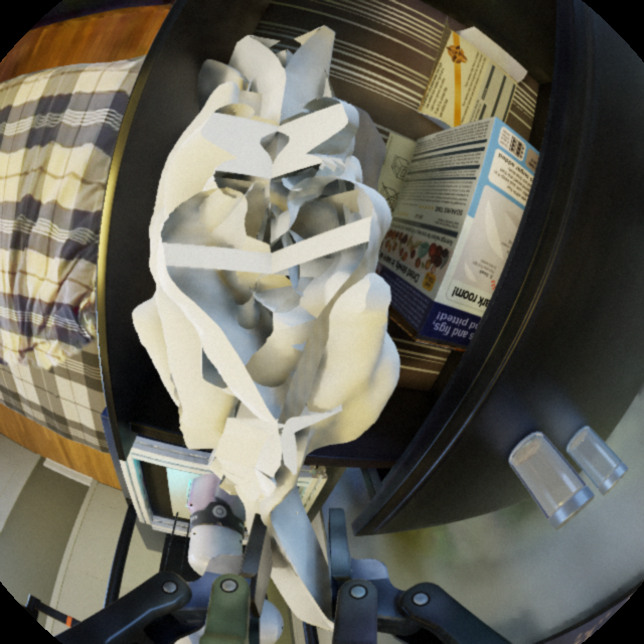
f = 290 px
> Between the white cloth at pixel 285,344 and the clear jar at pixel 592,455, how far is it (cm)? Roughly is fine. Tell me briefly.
Roughly 38 centimeters in a straight line.
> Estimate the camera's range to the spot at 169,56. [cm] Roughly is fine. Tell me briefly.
Somewhere near 9 centimeters.
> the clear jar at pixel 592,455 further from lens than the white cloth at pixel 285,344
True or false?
True.
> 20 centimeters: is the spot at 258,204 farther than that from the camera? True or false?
False.
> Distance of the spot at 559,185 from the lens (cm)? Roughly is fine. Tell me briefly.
11 centimeters, roughly.
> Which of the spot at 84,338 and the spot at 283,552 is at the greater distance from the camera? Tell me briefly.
The spot at 84,338, I'd say.
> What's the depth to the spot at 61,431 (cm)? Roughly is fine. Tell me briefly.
I'd estimate 79 centimeters.
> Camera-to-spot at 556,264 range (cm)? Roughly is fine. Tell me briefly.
It's 13 centimeters away.
